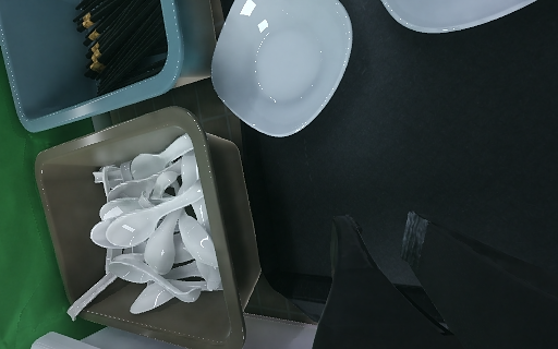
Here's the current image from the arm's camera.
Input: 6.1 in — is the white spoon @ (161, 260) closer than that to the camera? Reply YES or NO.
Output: NO
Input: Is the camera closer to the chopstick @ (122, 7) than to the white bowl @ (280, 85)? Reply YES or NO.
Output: NO
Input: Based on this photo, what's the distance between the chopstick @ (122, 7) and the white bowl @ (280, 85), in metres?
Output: Around 0.252 m, point to point.
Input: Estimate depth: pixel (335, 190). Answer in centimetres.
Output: Maybe 25.3 cm.
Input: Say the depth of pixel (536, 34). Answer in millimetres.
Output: It's about 173 mm away.
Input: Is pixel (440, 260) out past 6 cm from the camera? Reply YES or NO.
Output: YES
